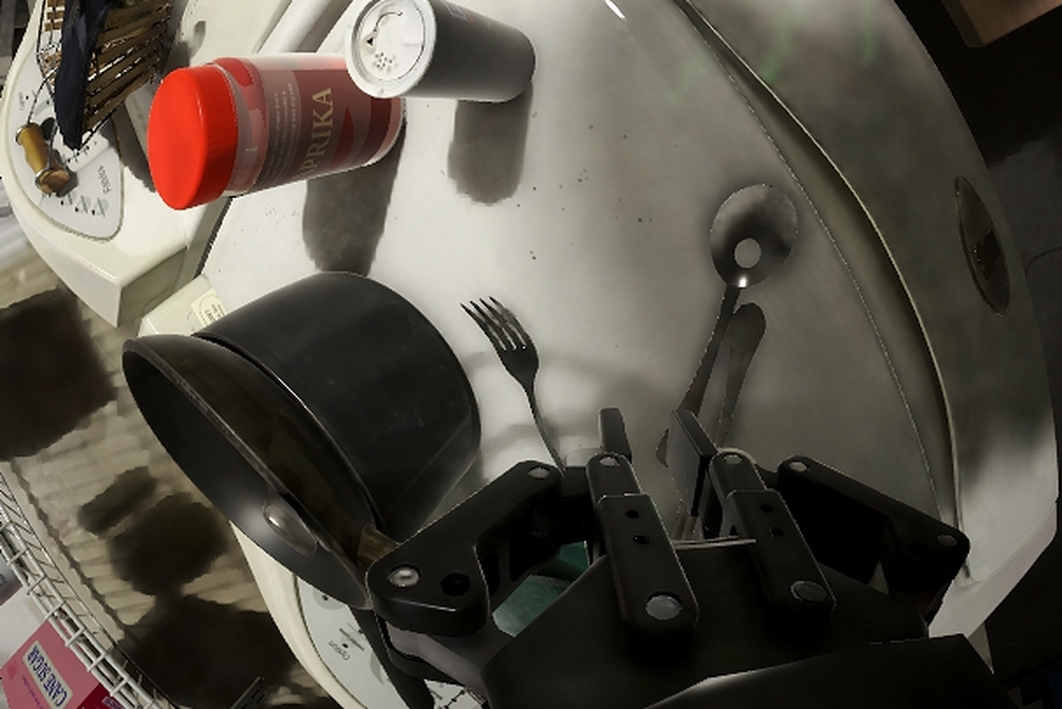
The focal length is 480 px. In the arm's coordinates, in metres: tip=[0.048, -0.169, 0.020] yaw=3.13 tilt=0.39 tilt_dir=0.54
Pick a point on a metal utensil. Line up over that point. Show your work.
Metal utensil: pixel (747, 342)
Where the gripper would land: (676, 333)
Offset right in the image ≈ 0.036 m
Offset up in the image ≈ 0.003 m
Image right, in the arm's axes = (cos(yaw), sin(yaw)) = (cos(3.13), sin(3.13)) = (-1.000, 0.012)
Image up, in the arm's axes = (-sin(yaw), cos(yaw)) = (-0.012, -1.000)
Move = offset right * image right + offset up * image up = 0.036 * (-1.000, 0.012) + 0.003 * (-0.012, -1.000) = (-0.036, -0.003) m
New position = tip + move = (0.048, -0.169) + (-0.036, -0.003) = (0.012, -0.172) m
Distance to move = sqrt((-0.036)^2 + (-0.003)^2) = 0.036 m
Lined up before moving (within 0.02 m)? 0.036 >= 0.02, so no
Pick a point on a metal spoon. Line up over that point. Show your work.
Metal spoon: pixel (761, 214)
Where the gripper would land: (676, 333)
Offset right in the image ≈ 0.033 m
Offset up in the image ≈ 0.068 m
Image right, in the arm's axes = (cos(yaw), sin(yaw)) = (cos(3.13), sin(3.13)) = (-1.000, 0.012)
Image up, in the arm's axes = (-sin(yaw), cos(yaw)) = (-0.012, -1.000)
Move = offset right * image right + offset up * image up = 0.033 * (-1.000, 0.012) + 0.068 * (-0.012, -1.000) = (-0.034, -0.068) m
New position = tip + move = (0.048, -0.169) + (-0.034, -0.068) = (0.014, -0.237) m
Distance to move = sqrt((-0.034)^2 + (-0.068)^2) = 0.076 m
Lined up before moving (within 0.02 m)? 0.076 >= 0.02, so no
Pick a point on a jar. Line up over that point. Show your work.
Jar: pixel (312, 118)
Where the gripper would land: (676, 333)
Offset right in the image ≈ -0.156 m
Offset up in the image ≈ 0.111 m
Image right, in the arm's axes = (cos(yaw), sin(yaw)) = (cos(3.13), sin(3.13)) = (-1.000, 0.012)
Image up, in the arm's axes = (-sin(yaw), cos(yaw)) = (-0.012, -1.000)
Move = offset right * image right + offset up * image up = -0.156 * (-1.000, 0.012) + 0.111 * (-0.012, -1.000) = (0.155, -0.113) m
New position = tip + move = (0.048, -0.169) + (0.155, -0.113) = (0.203, -0.282) m
Distance to move = sqrt(0.155^2 + (-0.113)^2) = 0.192 m
Lined up before moving (within 0.02 m)? 0.192 >= 0.02, so no
